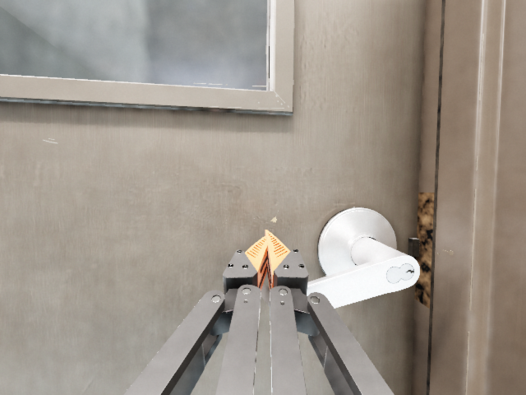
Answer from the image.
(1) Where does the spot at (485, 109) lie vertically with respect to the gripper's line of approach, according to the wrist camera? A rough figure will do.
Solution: 0.12 m up.
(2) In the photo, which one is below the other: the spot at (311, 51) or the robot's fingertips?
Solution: In the photo, the robot's fingertips are below the spot at (311, 51).
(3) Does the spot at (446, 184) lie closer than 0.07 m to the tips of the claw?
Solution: no
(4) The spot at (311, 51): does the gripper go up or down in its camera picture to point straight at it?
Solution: Go up.
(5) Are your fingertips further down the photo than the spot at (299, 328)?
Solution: No.
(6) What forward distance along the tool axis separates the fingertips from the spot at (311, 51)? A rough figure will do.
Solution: 0.09 m forward.
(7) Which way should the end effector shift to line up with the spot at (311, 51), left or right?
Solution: My answer: right.
